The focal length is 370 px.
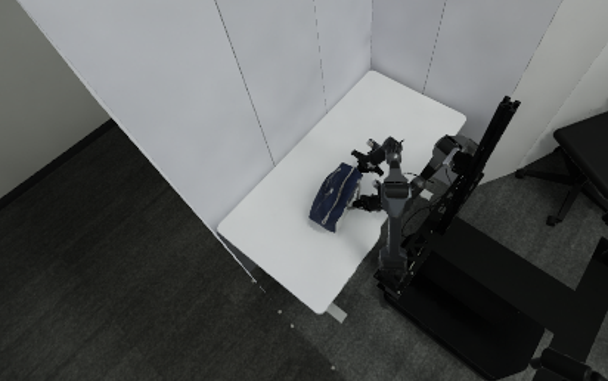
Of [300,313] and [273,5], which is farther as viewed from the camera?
[300,313]

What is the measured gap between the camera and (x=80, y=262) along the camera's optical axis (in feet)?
7.987

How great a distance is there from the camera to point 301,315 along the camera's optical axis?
2112 mm

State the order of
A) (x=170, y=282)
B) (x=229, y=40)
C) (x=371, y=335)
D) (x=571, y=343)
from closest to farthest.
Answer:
1. (x=229, y=40)
2. (x=571, y=343)
3. (x=371, y=335)
4. (x=170, y=282)

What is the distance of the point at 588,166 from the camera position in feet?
5.922

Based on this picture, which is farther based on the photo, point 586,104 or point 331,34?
point 586,104

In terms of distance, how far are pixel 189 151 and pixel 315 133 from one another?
2.354 feet

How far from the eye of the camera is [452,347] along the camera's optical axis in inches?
72.29

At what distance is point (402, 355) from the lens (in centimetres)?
195.0

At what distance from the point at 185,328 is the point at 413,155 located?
1.577 metres

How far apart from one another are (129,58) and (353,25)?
106.1cm

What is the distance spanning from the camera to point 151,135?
113.9 centimetres

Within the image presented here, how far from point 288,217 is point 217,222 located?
1.052ft

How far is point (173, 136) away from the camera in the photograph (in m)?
1.206

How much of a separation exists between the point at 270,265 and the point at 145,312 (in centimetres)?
111.0

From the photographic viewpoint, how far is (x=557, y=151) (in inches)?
93.35

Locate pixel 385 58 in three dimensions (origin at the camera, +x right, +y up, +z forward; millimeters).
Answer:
(436, 701, 1885)

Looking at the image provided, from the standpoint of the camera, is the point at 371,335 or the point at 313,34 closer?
the point at 313,34

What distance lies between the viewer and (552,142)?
222.0cm

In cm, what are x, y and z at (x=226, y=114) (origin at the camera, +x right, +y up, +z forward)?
(-27.5, 27.5, 132.9)

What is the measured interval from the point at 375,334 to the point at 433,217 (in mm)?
802

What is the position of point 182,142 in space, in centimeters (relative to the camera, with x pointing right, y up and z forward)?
(-40.1, 16.2, 124.9)

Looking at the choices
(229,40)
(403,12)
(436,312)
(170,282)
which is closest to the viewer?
(229,40)
